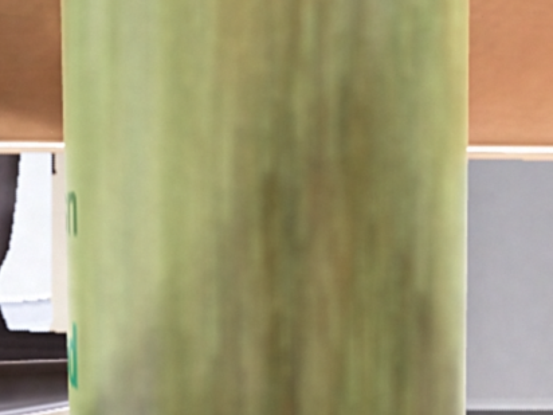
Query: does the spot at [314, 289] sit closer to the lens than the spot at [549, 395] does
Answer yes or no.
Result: Yes.
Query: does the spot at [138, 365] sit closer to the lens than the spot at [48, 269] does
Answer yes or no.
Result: Yes.
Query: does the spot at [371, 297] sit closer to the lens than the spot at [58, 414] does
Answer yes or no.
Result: Yes.
